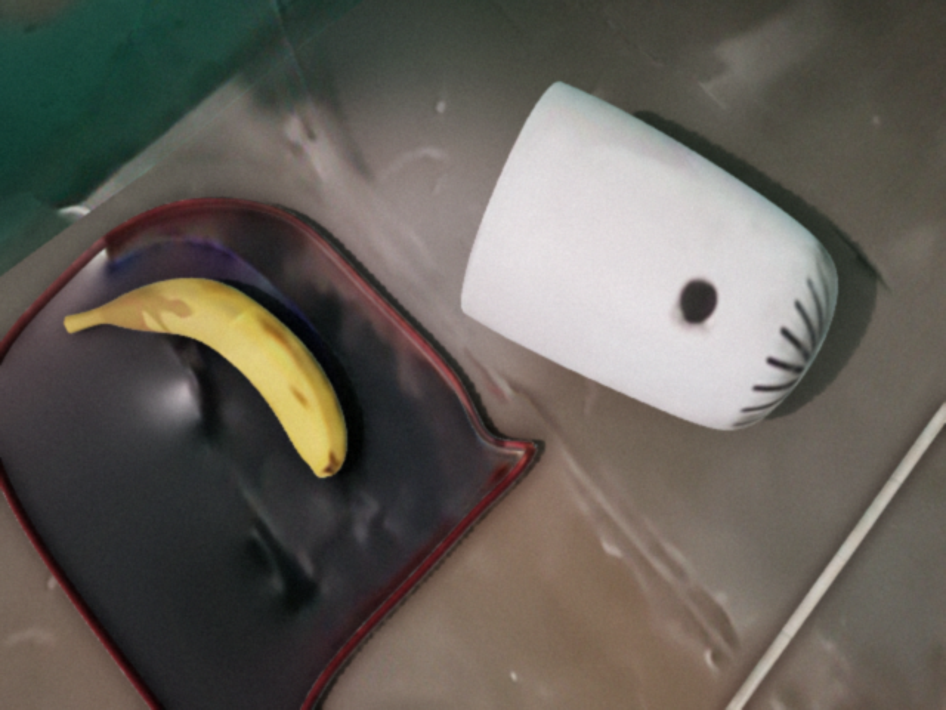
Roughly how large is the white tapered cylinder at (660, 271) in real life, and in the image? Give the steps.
Physical size ≈ 14.3 cm
Edge pixels: (495, 189), (818, 351)
Size in pixels = √((818 - 495)² + (351 - 189)²) = 361 px
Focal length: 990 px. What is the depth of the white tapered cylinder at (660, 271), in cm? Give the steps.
Depth = focal length × physical size / size in pixels = 990 × 14.3 / 361 = 39.2 cm
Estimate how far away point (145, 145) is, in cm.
52.8
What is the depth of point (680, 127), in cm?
49.9
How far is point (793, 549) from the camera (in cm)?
44.9
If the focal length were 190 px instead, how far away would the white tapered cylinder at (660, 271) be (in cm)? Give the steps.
Depth = focal length × physical size / size in pixels = 190 × 14.3 / 361 = 7.5 cm
